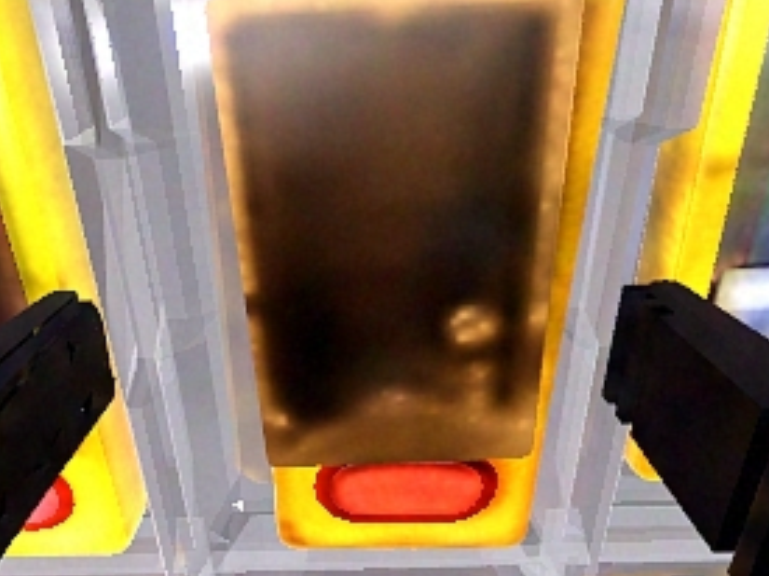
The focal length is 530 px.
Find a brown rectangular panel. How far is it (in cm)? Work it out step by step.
Pixel: (429, 110)
Endpoints: (235, 233), (558, 216)
Span in pixels = √((558 - 235)² + (233 - 216)²) = 323 px
True span ≈ 5.5 cm
Depth = focal length · true span / span in pixels = 530 · 5.5 / 323 = 9.0 cm
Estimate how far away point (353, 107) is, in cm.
8.2
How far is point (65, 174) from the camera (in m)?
0.099
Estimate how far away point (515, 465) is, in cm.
11.4
